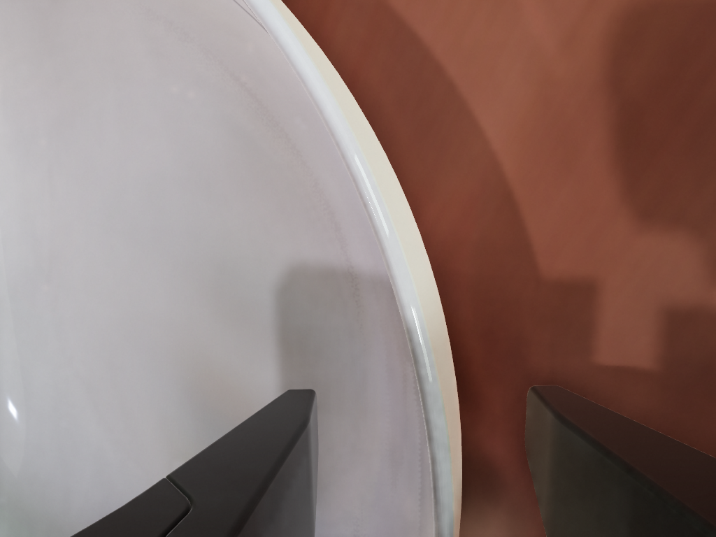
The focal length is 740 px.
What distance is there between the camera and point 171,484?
70 millimetres

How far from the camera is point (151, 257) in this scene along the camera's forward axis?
0.165 metres

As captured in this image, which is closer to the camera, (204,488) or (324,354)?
(204,488)

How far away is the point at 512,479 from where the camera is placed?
0.424 feet

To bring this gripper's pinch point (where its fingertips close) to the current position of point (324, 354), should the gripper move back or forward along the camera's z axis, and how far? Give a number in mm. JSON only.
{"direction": "forward", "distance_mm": 32}

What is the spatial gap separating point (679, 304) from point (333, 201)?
0.056m

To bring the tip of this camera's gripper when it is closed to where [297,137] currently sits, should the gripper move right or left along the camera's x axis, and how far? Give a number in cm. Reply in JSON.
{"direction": "left", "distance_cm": 2.0}

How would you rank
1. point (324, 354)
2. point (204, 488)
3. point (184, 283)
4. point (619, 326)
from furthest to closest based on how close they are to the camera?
point (184, 283) > point (324, 354) > point (619, 326) > point (204, 488)

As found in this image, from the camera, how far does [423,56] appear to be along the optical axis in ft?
0.391

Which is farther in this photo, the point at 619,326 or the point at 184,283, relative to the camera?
the point at 184,283

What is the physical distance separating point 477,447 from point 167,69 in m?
0.093

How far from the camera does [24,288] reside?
196 mm

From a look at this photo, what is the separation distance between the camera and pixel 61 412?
0.199 m

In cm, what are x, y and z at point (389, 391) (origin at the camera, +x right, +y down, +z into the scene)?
(0.5, 2.1, 12.8)

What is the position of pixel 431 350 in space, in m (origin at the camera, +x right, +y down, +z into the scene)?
(0.008, 0.009, 0.083)

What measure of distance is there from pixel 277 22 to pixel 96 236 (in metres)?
0.108

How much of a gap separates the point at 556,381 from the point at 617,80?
4.8 centimetres

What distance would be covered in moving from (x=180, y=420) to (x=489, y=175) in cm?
9.8

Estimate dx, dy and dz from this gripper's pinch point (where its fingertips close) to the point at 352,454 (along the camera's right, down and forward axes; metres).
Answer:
(-0.010, 0.013, 0.033)

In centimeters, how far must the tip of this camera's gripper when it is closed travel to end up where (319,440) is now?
4.4

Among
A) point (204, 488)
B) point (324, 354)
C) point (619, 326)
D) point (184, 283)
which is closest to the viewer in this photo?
point (204, 488)

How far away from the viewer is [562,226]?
11.2 centimetres

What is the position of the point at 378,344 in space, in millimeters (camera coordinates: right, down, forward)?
(4, 13, 128)

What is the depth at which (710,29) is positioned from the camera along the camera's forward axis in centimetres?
9.4

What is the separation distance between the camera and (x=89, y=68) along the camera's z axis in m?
0.157

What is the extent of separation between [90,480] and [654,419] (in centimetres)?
14.7

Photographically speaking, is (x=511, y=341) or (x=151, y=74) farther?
(x=151, y=74)
